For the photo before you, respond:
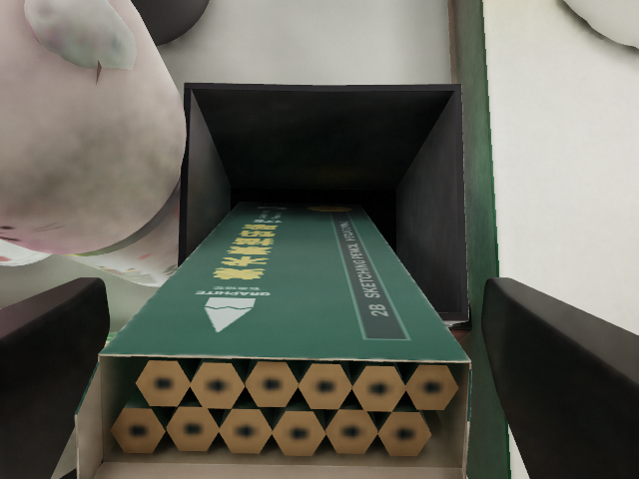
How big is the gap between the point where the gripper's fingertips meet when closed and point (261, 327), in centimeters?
2.1

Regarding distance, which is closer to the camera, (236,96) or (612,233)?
(236,96)

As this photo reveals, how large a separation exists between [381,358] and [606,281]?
157 mm

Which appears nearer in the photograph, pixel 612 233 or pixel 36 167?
pixel 36 167

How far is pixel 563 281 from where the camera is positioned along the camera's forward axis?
21.4 centimetres

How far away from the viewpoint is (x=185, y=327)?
0.312 feet

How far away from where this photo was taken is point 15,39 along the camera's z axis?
0.332 ft

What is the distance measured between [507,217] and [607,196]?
0.04m

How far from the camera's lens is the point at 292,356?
8.4 centimetres

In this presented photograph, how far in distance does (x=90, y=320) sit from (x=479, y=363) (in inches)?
7.04

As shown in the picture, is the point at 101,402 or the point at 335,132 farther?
the point at 335,132

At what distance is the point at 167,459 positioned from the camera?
8.7 cm

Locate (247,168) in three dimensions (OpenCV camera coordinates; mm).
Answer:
(-27, -26, 236)

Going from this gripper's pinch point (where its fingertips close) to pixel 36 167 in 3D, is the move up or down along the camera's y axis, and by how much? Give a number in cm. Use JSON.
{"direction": "up", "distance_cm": 2.4}

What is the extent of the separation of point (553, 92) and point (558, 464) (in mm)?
165

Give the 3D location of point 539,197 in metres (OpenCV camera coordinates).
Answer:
(0.074, -0.014, 0.217)

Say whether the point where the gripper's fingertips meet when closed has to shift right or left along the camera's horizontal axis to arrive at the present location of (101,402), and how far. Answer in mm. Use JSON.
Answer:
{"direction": "left", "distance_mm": 24}

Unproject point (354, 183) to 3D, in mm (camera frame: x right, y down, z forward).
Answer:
(14, -23, 257)

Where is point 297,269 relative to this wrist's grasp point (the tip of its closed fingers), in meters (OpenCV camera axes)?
(0.000, -0.006, 0.019)

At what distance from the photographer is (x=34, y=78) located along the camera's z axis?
0.10 metres

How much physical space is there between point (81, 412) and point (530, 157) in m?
0.18

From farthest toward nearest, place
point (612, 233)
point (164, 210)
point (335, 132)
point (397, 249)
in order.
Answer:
point (397, 249) > point (612, 233) > point (335, 132) > point (164, 210)

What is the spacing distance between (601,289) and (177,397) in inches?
6.72

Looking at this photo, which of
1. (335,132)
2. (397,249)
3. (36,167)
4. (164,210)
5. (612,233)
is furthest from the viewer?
(397,249)

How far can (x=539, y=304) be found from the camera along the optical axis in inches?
3.81

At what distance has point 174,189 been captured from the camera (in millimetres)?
165

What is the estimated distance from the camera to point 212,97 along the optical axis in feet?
0.55
